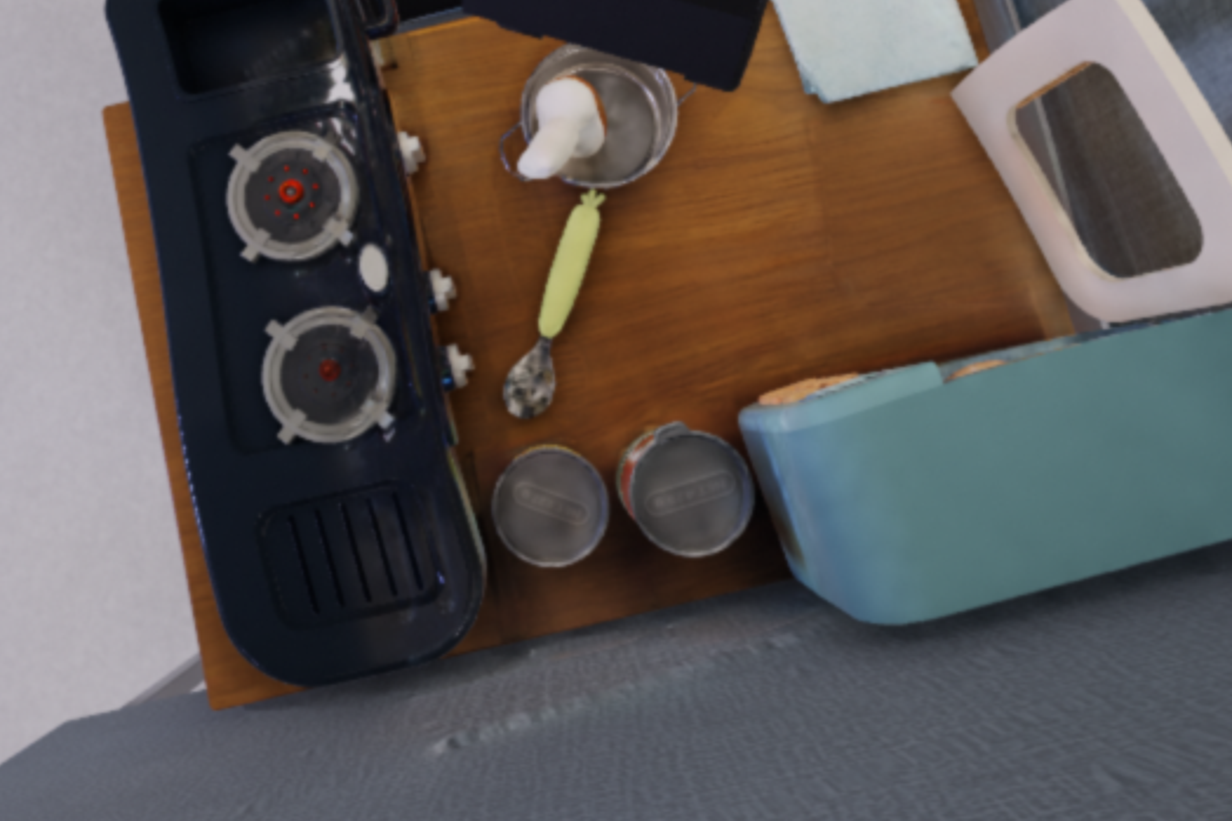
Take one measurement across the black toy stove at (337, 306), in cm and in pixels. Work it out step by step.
Actual size ≈ 17.8 cm
Opposite edges: (167, 337), (453, 286)
Size in the image = sqrt((453 - 167)^2 + (337 - 286)^2) = 291 px
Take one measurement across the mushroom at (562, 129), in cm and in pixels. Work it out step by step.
Actual size ≈ 4.4 cm
Opposite edges: (538, 123), (604, 141)
Size in the image = sqrt((604 - 538)^2 + (141 - 123)^2) = 68 px
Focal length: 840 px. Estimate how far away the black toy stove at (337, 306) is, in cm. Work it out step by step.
Distance = focal length * actual size / size in the image = 840 * 17.8 / 291 = 51.4 cm
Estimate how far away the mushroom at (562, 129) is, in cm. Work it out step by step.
Distance = focal length * actual size / size in the image = 840 * 4.4 / 68 = 54.4 cm
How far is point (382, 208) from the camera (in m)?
0.516
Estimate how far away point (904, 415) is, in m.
0.384
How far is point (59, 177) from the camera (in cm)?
129.2
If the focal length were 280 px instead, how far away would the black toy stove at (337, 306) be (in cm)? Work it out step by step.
Distance = focal length * actual size / size in the image = 280 * 17.8 / 291 = 17.1 cm
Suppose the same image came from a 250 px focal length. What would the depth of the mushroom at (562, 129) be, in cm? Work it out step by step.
Distance = focal length * actual size / size in the image = 250 * 4.4 / 68 = 16.2 cm
